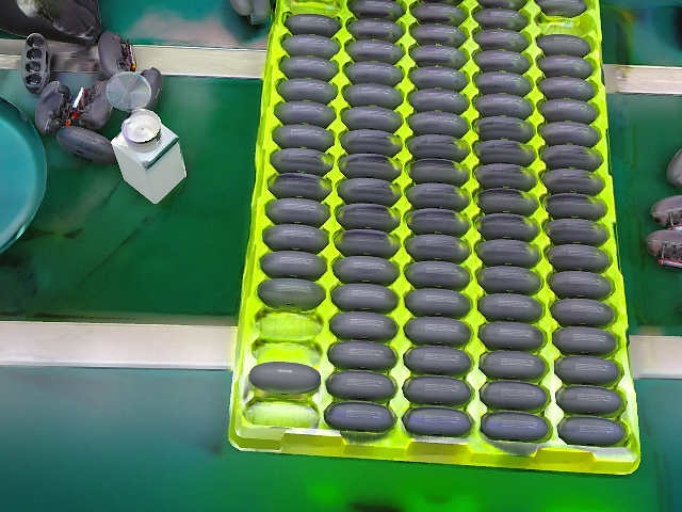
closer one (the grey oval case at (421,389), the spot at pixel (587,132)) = the grey oval case at (421,389)
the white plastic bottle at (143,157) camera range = 0.862 m
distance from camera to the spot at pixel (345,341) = 0.851 m
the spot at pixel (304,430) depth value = 0.816 m
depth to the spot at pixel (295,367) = 0.816 m
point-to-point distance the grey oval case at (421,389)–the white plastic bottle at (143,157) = 0.362 m
